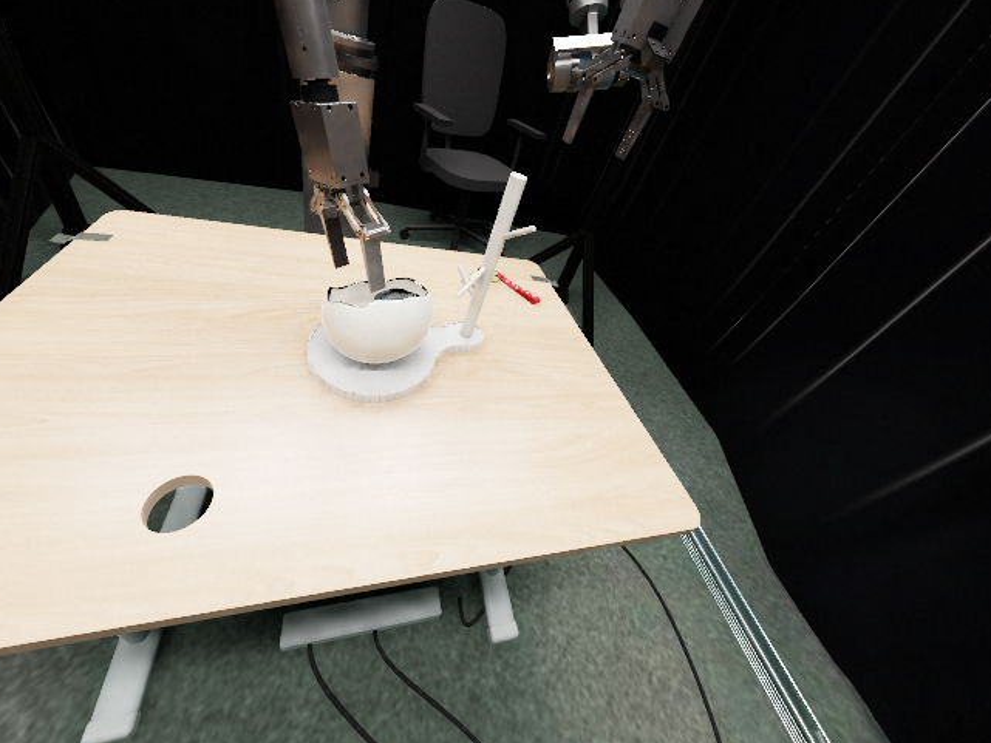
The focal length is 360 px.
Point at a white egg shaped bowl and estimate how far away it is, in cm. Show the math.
Position in the image: (385, 318)
Edge pixels: (323, 326), (432, 316)
Size in pixels = √((432 - 323)² + (326 - 316)²) = 109 px
Physical size ≈ 12.9 cm
Distance = focal length · physical size / size in pixels = 360 · 12.9 / 109 = 42.6 cm
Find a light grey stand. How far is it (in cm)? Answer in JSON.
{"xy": [453, 335], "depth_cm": 55.6}
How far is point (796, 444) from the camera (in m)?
1.166
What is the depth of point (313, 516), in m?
0.332
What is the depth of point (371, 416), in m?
0.428
